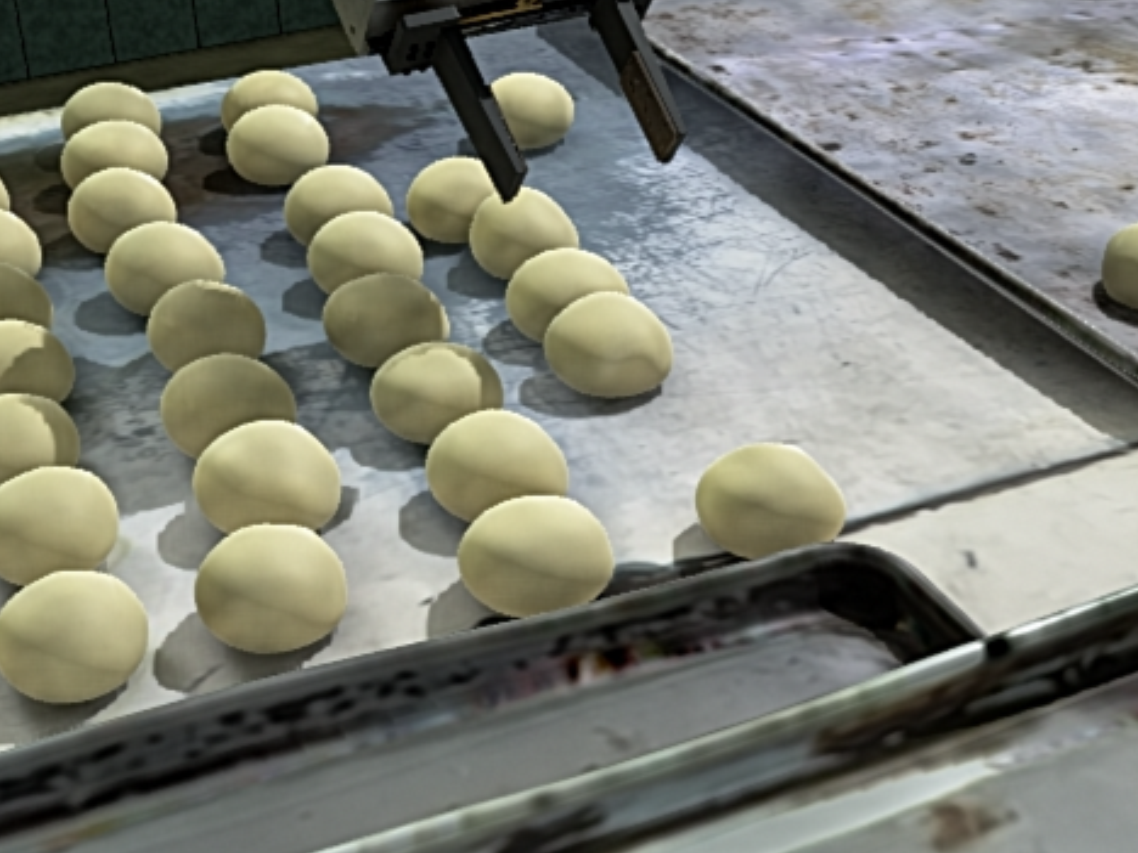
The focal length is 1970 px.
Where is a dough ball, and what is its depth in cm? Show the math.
Location: (76, 630)
Edge pixels: (69, 571), (69, 701)
Size in the image = 701 - 571 = 130 px
True size ~ 4.9 cm
Depth = focal length * true size / size in the image = 1970 * 4.9 / 130 = 74.3 cm
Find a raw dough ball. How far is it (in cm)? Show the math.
Location: (606, 326)
Edge pixels: (545, 343), (671, 343)
Size in the image = 671 - 545 = 126 px
True size ~ 5.9 cm
Depth = focal length * true size / size in the image = 1970 * 5.9 / 126 = 92.2 cm
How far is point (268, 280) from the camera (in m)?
1.04
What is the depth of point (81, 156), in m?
1.12
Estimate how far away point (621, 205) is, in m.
1.12
